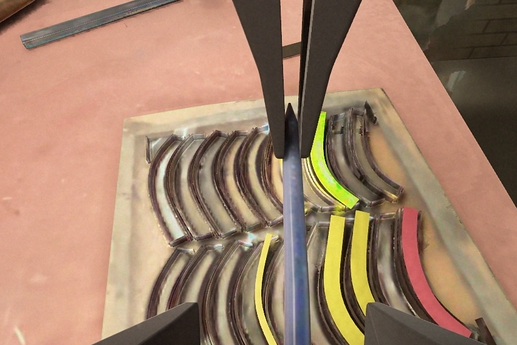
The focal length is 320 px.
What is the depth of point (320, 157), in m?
0.231
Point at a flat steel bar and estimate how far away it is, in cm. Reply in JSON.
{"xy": [110, 17], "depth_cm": 37.5}
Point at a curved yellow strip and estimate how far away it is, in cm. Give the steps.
Location: (332, 263)
Opposite edges: (329, 224), (349, 344)
Span in pixels = sqrt((349 - 329)^2 + (344 - 224)^2) = 122 px
Physical span: about 6.6 cm
Distance from the camera = focal length * physical span / span in pixels = 320 * 6.6 / 122 = 17.3 cm
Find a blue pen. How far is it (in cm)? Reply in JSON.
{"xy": [295, 201], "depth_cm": 11.0}
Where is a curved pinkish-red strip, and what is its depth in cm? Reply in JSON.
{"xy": [410, 234], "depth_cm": 19.5}
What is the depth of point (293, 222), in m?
0.105
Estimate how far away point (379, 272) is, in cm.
18.9
